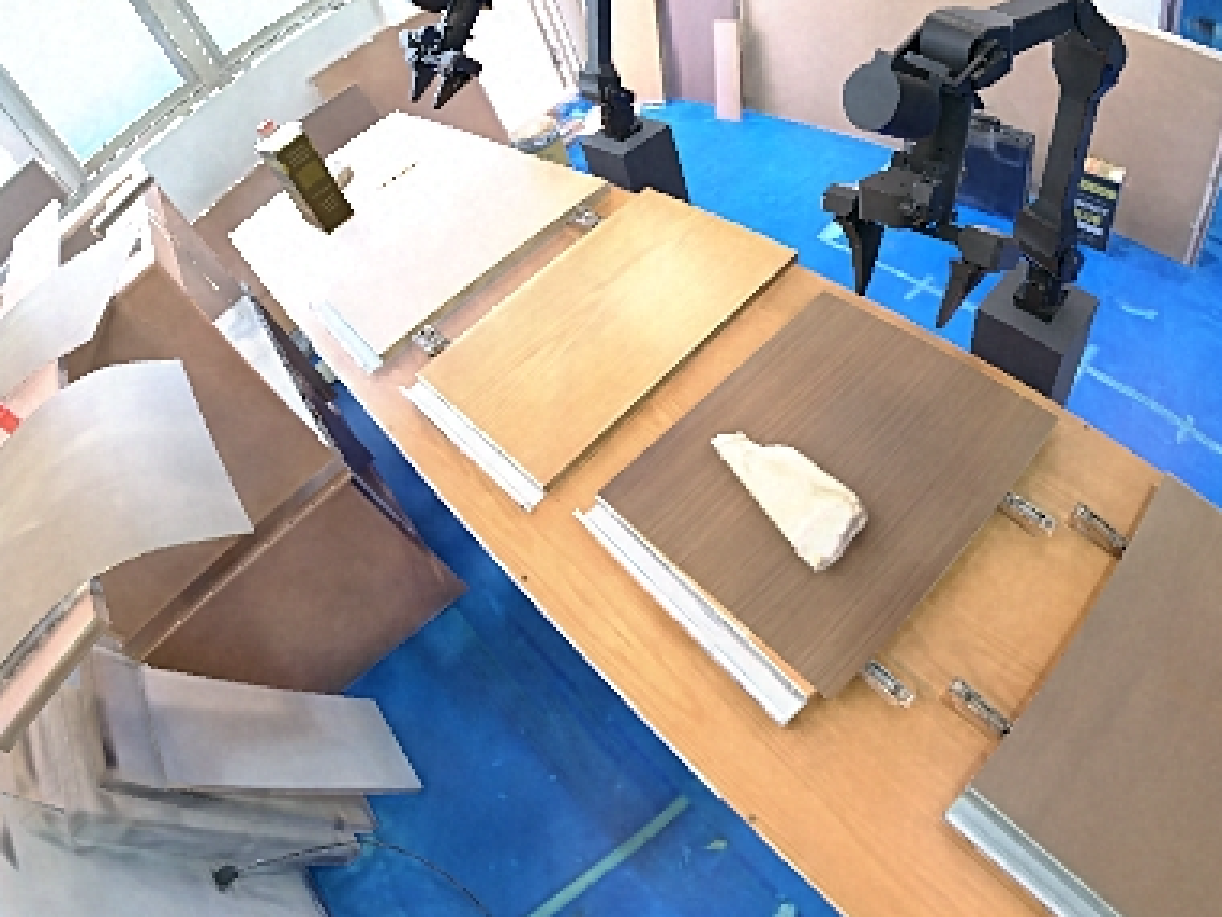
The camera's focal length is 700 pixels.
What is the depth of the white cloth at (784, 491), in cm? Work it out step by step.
Actual span ≈ 7.6 cm
Opposite edges: (762, 510), (817, 466)
Span in the image = √((817 − 762)² + (510 − 466)²) = 70 px
Depth = focal length × actual span ÷ span in the image = 700 × 7.6 ÷ 70 = 76.0 cm
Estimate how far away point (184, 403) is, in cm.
68.8
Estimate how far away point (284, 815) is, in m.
1.113
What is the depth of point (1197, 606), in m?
0.506
